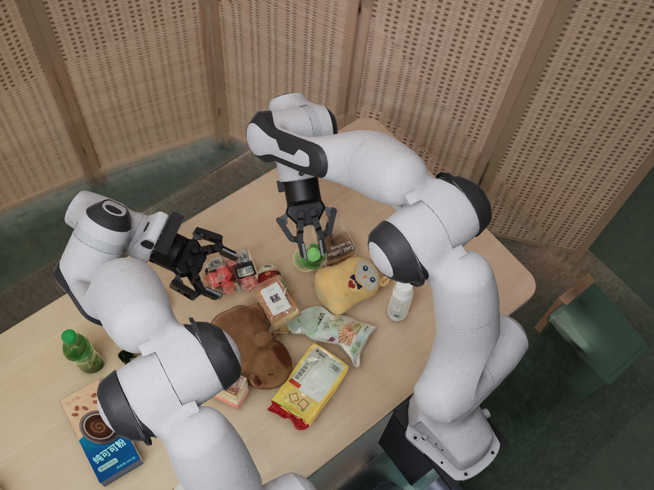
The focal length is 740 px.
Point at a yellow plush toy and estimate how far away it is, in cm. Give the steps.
Pixel: (354, 289)
Edge pixels: (318, 299), (374, 265)
Apparent size = √((374 − 318)² + (299 − 265)²) = 66 px
Physical size ≈ 16.3 cm
Depth = focal length × physical size ÷ apparent size = 740 × 16.3 ÷ 66 = 182.8 cm
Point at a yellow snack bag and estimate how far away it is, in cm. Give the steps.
Pixel: (324, 365)
Edge pixels: (286, 418), (332, 354)
Apparent size = √((332 − 286)² + (418 − 354)²) = 79 px
Physical size ≈ 18.0 cm
Depth = focal length × physical size ÷ apparent size = 740 × 18.0 ÷ 79 = 168.6 cm
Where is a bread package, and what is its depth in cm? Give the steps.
Pixel: (284, 307)
Edge pixels: (265, 280), (289, 321)
Apparent size = √((289 − 265)² + (321 − 280)²) = 48 px
Physical size ≈ 11.5 cm
Depth = focal length × physical size ÷ apparent size = 740 × 11.5 ÷ 48 = 177.3 cm
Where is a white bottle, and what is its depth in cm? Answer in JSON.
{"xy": [402, 302], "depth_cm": 172.6}
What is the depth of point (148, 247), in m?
1.43
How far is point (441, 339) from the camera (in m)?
1.29
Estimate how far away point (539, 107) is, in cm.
208.7
